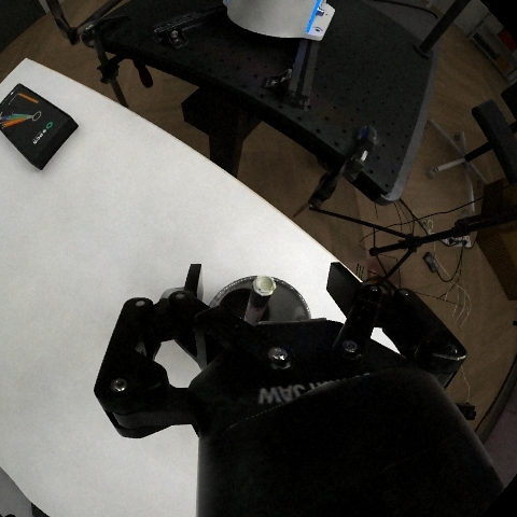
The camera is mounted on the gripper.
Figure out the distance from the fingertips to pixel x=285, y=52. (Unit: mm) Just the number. 374
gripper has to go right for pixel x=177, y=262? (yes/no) no
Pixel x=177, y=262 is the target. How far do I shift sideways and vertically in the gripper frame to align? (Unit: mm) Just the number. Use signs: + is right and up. [-85, -51]
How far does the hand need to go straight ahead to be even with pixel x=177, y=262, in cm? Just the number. 12.8
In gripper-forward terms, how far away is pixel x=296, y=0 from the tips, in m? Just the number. 0.161
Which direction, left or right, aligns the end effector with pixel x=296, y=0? right
